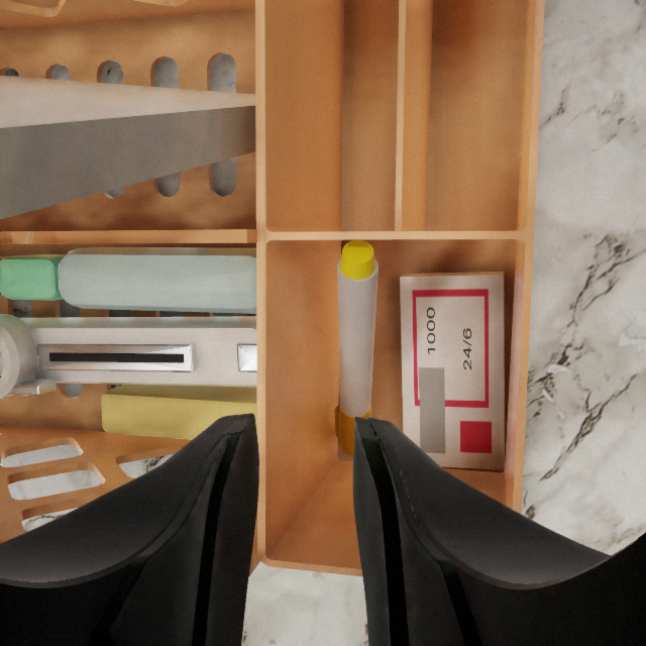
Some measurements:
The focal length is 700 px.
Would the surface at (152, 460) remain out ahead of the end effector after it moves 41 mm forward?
yes
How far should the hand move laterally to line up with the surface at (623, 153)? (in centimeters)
right: 9.9 cm
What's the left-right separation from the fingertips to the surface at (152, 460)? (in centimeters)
left: 6.6 cm
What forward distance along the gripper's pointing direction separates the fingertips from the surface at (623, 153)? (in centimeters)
11.7 cm
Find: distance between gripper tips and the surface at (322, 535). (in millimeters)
71 mm
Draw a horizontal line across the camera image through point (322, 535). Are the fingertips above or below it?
above
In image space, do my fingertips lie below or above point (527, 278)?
below
